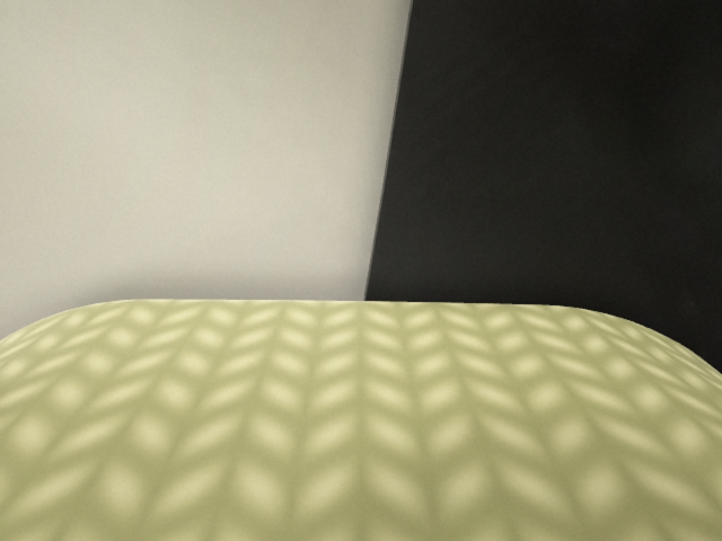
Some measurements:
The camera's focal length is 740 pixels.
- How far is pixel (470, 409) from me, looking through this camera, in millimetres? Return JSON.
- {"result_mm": 62}
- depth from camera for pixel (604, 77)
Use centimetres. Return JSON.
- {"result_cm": 9.4}
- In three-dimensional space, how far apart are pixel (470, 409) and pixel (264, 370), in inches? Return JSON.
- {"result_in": 0.8}
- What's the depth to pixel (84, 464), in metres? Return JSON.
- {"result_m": 0.053}
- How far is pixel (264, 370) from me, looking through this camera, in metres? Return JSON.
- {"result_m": 0.070}
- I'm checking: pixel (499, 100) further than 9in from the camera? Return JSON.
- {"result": false}
